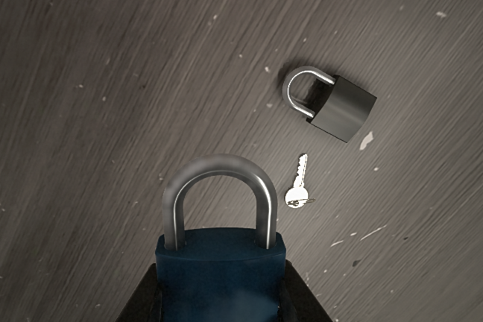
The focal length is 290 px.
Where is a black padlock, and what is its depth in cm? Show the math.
Location: (328, 113)
Edge pixels: (286, 77), (364, 122)
Size in the image = sqrt((364 - 286)^2 + (122 - 77)^2) = 90 px
Real size: about 5.3 cm
Distance from the camera = focal length * real size / size in the image = 290 * 5.3 / 90 = 17.1 cm
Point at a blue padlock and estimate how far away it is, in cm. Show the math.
Location: (235, 281)
Edge pixels: (155, 250), (286, 250)
Size in the image = 286 - 155 = 131 px
Real size: about 3.7 cm
Distance from the camera = focal length * real size / size in the image = 290 * 3.7 / 131 = 8.2 cm
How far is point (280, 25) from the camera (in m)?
0.163
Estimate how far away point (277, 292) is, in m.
0.085
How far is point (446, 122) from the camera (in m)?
0.188
